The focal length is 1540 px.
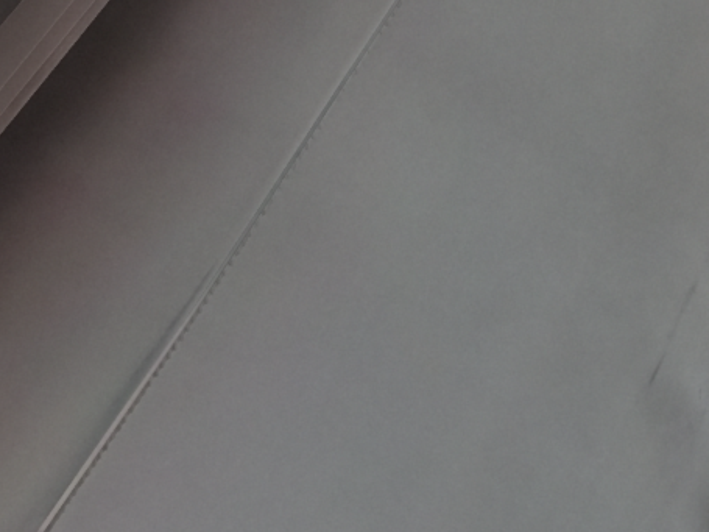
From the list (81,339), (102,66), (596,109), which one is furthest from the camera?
(596,109)

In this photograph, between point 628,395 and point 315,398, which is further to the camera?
point 628,395

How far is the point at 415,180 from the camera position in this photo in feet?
12.872

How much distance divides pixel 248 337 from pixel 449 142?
776mm

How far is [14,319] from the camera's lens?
3.498m

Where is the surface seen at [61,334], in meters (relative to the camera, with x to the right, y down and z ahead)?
(-0.668, 0.156, 3.519)

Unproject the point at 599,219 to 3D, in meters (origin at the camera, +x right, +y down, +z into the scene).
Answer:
(0.645, -0.123, 4.049)

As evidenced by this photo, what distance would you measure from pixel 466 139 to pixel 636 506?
1.029 metres

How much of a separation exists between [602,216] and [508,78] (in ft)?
1.455

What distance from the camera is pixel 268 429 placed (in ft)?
11.781

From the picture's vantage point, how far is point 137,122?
3747 mm

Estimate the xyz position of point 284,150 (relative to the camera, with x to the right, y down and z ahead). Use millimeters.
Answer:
(-175, -288, 3840)

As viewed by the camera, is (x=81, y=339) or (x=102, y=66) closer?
(x=81, y=339)

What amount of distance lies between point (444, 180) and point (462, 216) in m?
0.104

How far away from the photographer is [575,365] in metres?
3.886

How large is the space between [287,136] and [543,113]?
2.367ft

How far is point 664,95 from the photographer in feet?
13.923

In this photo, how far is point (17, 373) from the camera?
346.0 cm

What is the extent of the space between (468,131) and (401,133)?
0.188 metres

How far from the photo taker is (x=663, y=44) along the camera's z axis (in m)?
4.300

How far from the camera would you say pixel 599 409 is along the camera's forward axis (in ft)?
12.681

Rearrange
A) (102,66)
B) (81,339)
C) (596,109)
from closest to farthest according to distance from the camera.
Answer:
1. (81,339)
2. (102,66)
3. (596,109)
